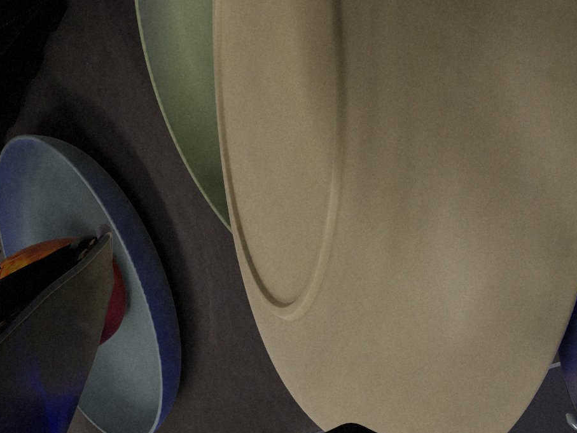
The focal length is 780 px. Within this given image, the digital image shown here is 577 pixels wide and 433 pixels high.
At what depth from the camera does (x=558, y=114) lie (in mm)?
109

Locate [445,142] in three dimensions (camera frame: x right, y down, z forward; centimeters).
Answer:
(2.3, -1.1, 11.5)

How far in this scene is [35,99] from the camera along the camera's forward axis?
1.597ft

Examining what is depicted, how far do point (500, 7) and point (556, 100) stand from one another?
1.5 centimetres

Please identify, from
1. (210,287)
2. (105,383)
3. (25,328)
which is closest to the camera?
(25,328)

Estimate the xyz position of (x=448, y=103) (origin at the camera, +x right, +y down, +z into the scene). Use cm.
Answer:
(2.3, -1.6, 11.3)

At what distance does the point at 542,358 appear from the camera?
127 millimetres

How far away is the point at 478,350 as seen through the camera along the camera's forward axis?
0.127 metres

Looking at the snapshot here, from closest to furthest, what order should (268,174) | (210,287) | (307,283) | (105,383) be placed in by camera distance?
(307,283) < (268,174) < (210,287) < (105,383)

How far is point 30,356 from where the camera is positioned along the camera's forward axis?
107 millimetres

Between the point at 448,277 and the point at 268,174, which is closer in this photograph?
the point at 448,277

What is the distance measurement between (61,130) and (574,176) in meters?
0.404

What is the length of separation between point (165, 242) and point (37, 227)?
0.157 meters

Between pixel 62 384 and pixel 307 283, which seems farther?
pixel 307 283

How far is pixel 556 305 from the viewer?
0.120 m

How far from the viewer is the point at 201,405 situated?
0.444 metres

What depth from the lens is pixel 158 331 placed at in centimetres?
39.6

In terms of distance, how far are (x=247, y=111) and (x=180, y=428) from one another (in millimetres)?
310

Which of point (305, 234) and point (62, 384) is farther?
point (305, 234)

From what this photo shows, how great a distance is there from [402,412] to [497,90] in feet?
0.215

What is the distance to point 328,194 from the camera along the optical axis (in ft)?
0.475

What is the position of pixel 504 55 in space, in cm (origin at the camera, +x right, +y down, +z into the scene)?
(3.0, -2.2, 10.8)
